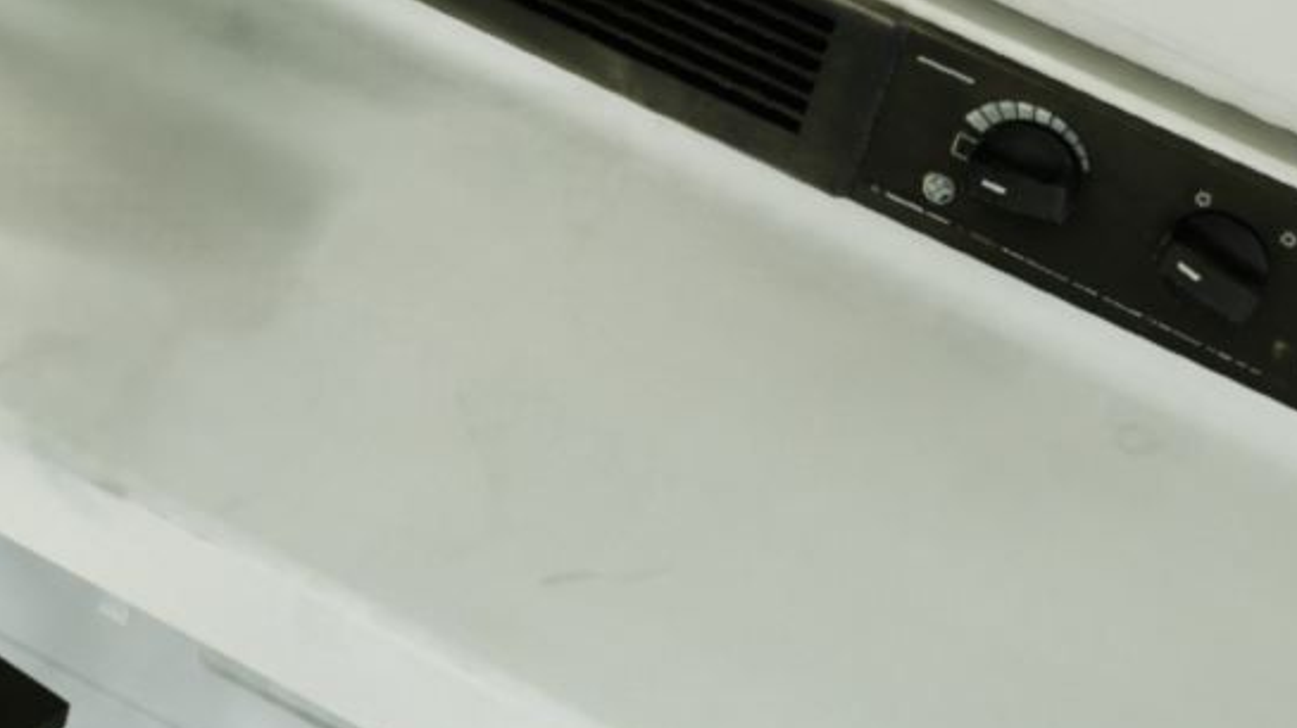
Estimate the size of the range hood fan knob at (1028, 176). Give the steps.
Actual size: about 2.8 cm
Edge pixels: (983, 135), (1068, 213)
Apparent size = sqrt((1068 - 983)^2 + (213 - 135)^2) = 115 px
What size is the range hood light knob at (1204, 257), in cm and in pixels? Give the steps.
Actual size: about 2.6 cm
Edge pixels: (1168, 233), (1263, 296)
Apparent size = sqrt((1263 - 1168)^2 + (296 - 233)^2) = 114 px
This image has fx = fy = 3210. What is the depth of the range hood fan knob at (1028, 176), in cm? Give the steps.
Distance = focal length * actual size / apparent size = 3210 * 2.8 / 115 = 78.2 cm
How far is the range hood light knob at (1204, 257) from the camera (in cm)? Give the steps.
Distance = focal length * actual size / apparent size = 3210 * 2.6 / 114 = 73.2 cm
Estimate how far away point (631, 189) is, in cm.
82.0
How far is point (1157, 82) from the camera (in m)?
0.762
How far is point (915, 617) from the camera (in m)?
0.763
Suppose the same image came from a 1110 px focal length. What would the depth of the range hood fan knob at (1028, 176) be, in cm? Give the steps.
Distance = focal length * actual size / apparent size = 1110 * 2.8 / 115 = 27.0 cm
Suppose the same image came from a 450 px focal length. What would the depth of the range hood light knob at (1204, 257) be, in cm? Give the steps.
Distance = focal length * actual size / apparent size = 450 * 2.6 / 114 = 10.3 cm
